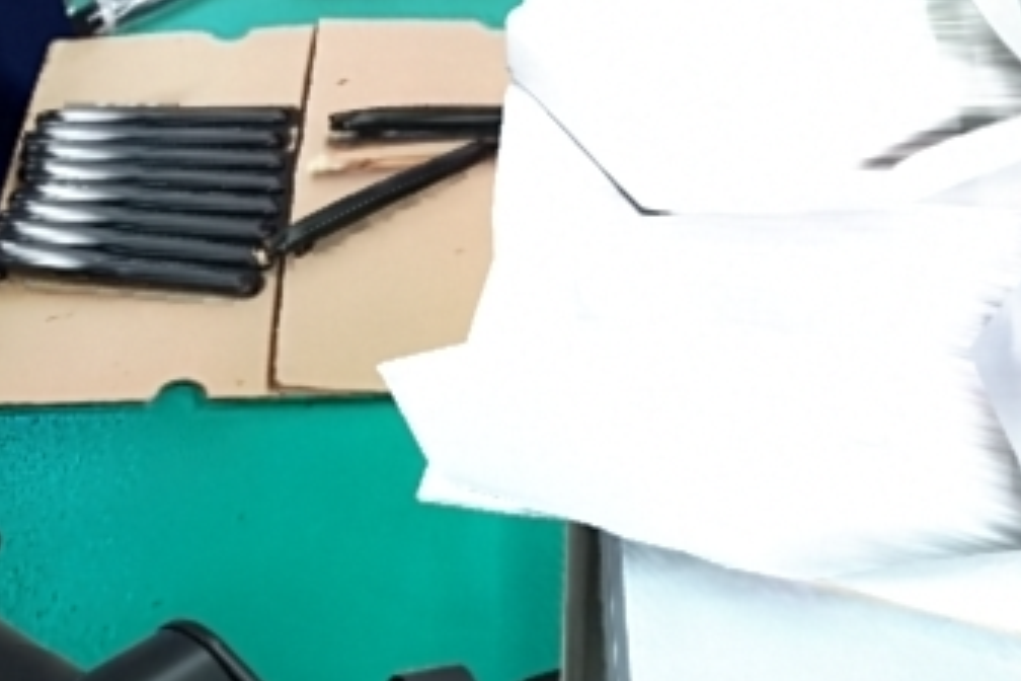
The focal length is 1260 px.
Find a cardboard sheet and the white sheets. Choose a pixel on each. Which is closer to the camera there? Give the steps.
Cardboard sheet: at (62, 345), depth: about 97.7 cm
White sheets: at (806, 448), depth: about 37.2 cm
Compare the depths: 37.2 < 97.7
Closer: white sheets
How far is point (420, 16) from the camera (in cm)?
119.9
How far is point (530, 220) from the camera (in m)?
0.464
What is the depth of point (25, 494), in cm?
89.5
